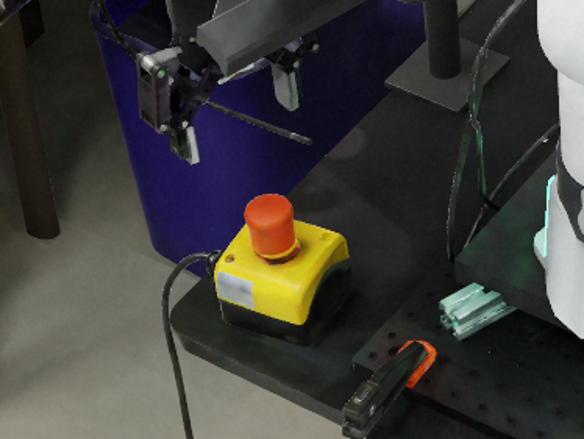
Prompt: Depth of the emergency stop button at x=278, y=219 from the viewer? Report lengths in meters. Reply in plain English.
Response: It's about 2.30m away.

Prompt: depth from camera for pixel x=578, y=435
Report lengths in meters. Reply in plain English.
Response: Somewhere near 2.23m.

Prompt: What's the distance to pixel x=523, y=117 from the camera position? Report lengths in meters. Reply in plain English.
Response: I'd say 2.51m.

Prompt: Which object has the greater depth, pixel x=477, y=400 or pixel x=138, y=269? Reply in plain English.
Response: Pixel x=138, y=269 is further.

